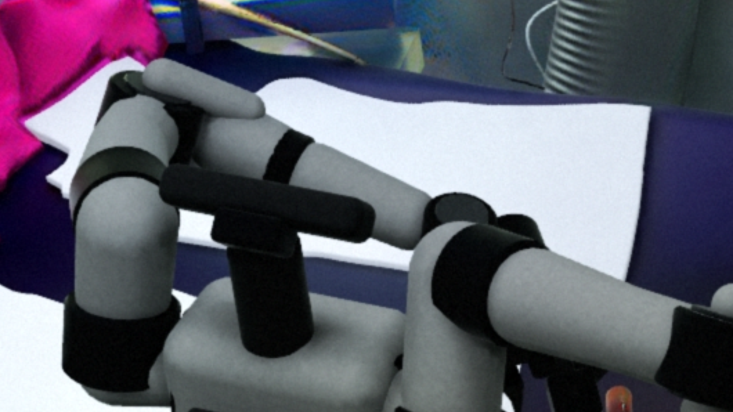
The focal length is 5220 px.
Q: How far from the camera would you say the spot at x=197, y=237 is (m)?
A: about 5.17 metres
Q: Camera-wise, the spot at x=166, y=235 or the spot at x=369, y=159, which is closer?
A: the spot at x=166, y=235
Q: I want to know how far the spot at x=166, y=235 is from the spot at x=197, y=237. Use m.
A: about 0.96 metres
Q: the spot at x=416, y=335 vs the spot at x=642, y=130, which is further away
A: the spot at x=642, y=130
